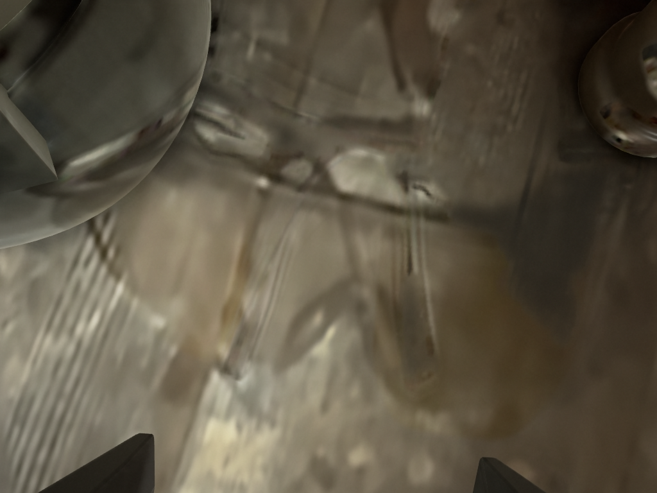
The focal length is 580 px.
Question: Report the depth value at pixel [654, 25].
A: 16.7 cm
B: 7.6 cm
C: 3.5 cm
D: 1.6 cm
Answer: A

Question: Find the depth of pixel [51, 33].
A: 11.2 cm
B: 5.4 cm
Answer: A

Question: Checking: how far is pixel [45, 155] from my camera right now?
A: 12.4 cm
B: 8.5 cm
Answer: A

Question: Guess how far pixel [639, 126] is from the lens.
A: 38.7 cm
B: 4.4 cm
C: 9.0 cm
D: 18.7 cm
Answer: D

